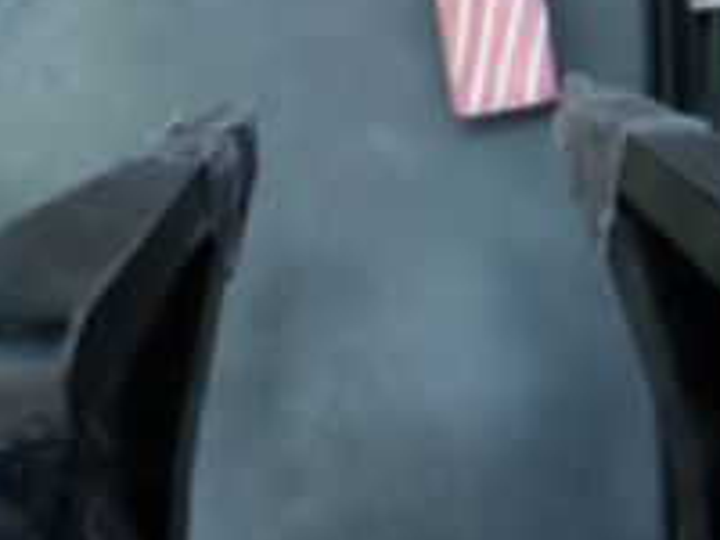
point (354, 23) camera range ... 219 millimeters
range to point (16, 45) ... 220 millimeters
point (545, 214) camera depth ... 233 millimeters
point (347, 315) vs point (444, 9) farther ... Point (347, 315)
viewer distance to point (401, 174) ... 230 millimeters
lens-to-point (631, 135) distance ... 115 millimeters
